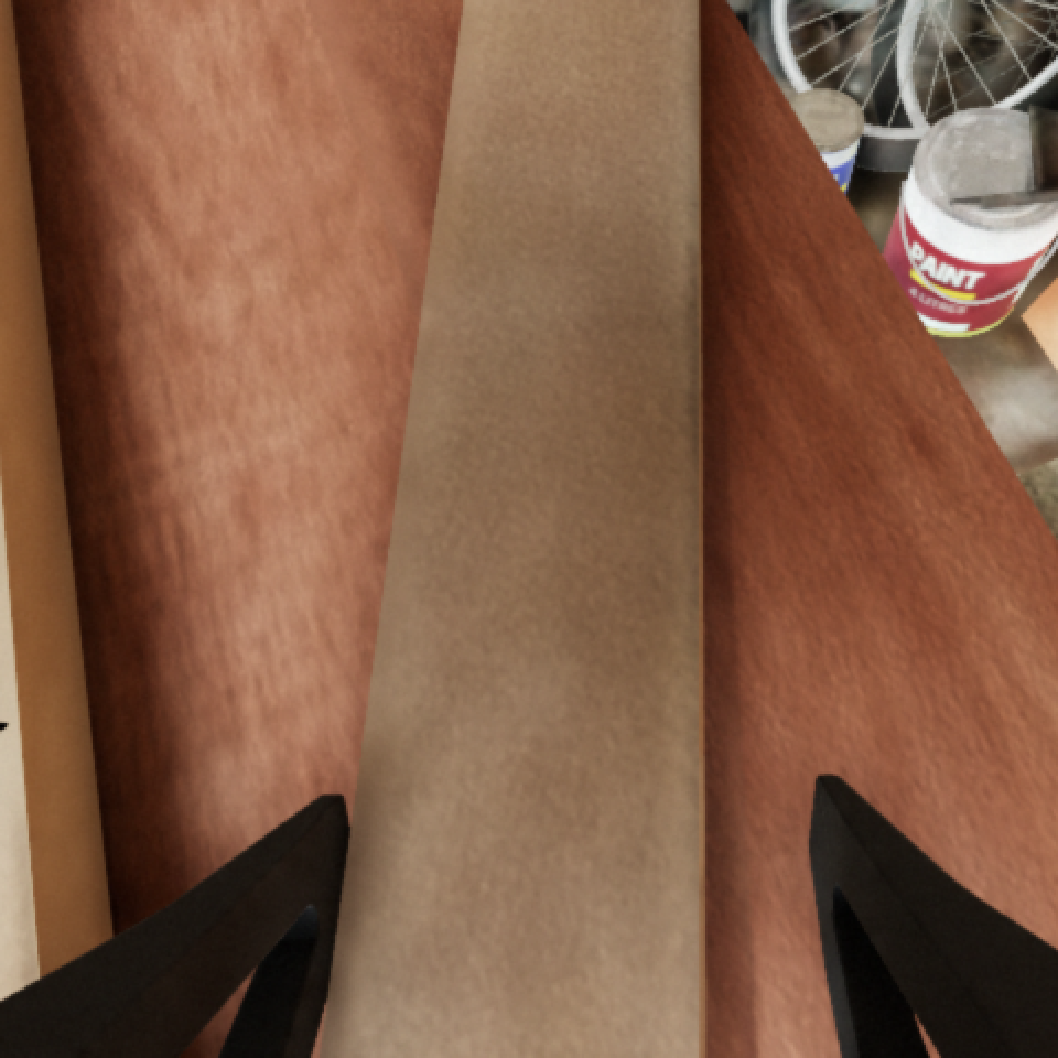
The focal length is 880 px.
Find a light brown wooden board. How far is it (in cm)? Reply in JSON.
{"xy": [541, 781], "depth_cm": 12.6}
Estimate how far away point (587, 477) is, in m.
0.144
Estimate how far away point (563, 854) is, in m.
0.122
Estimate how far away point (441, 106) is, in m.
0.199
